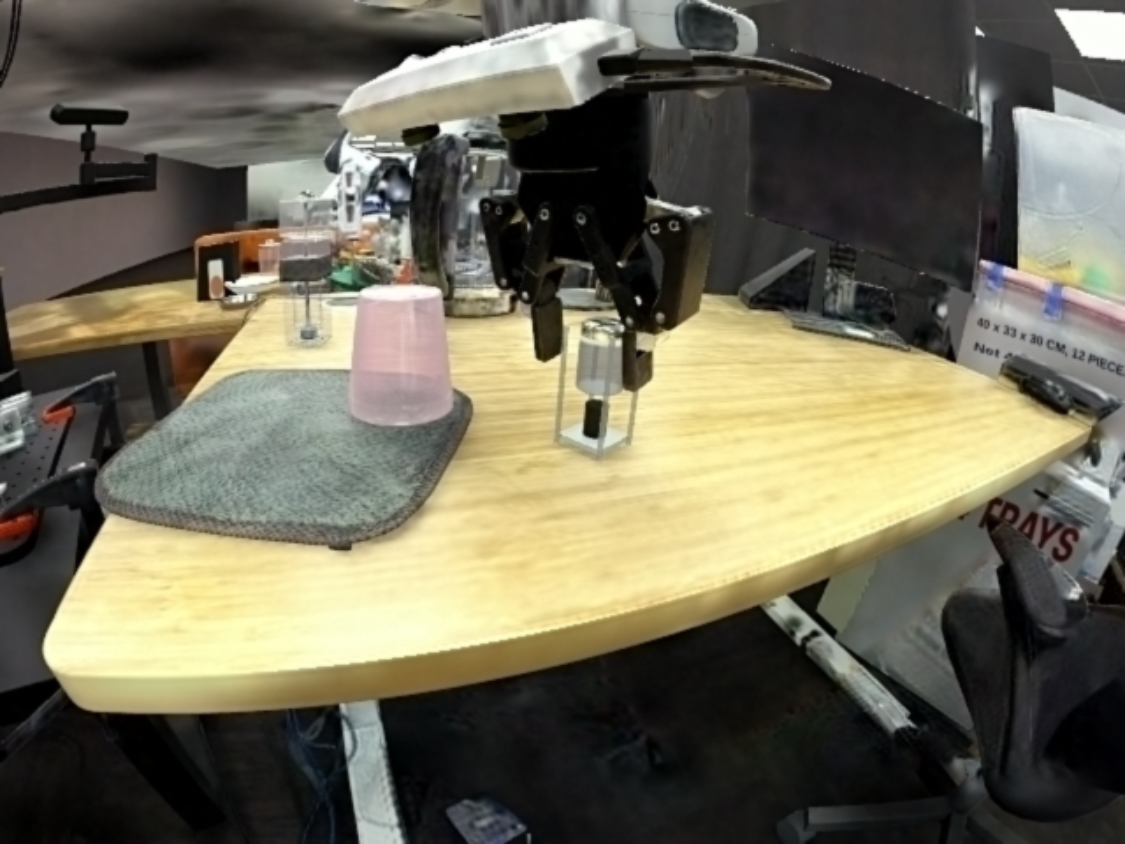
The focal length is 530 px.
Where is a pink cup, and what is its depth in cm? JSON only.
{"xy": [387, 347], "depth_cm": 31.0}
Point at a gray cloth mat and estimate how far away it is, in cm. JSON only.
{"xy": [278, 421], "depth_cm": 32.2}
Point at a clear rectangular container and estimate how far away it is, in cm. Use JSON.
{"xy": [301, 312], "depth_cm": 48.1}
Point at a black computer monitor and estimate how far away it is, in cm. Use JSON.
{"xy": [842, 139], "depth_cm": 69.7}
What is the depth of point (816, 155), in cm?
71.0
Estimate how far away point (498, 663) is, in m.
0.18
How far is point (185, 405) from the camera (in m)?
0.33
